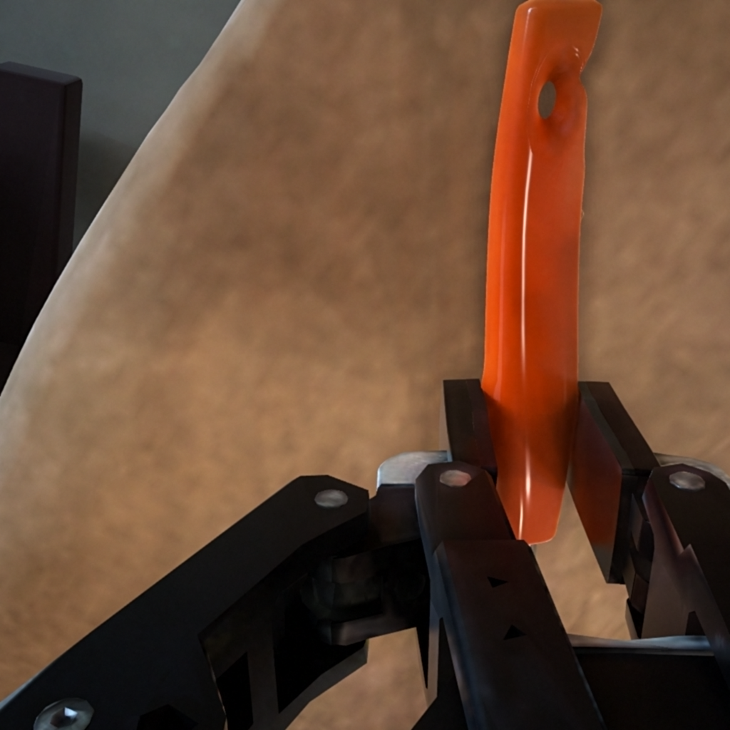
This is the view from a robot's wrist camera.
| the point at column 524, row 88 distance to camera | 0.13 m |
| the point at column 426, row 624-to-point at column 122, row 511 depth gap | 0.09 m |
| distance to the point at column 10, row 596 minus distance to the point at column 709, row 287 | 0.04 m |
| the point at column 424, row 224 distance to camera | 0.18 m |
| the point at column 430, row 701 camera depth | 0.11 m |
